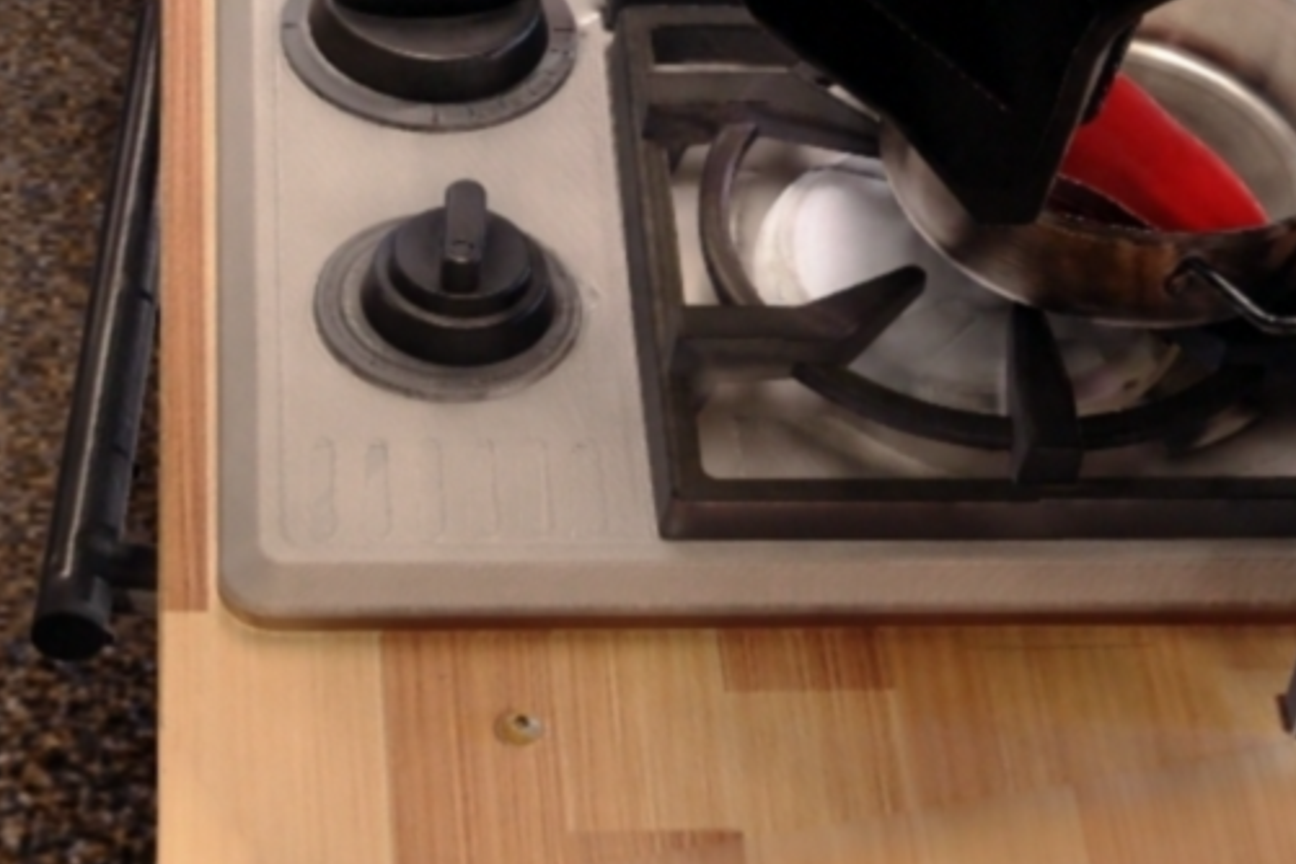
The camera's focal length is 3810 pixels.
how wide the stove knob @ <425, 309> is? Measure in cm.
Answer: 3.2 centimeters
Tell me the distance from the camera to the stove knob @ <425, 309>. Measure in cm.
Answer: 68.9 centimeters
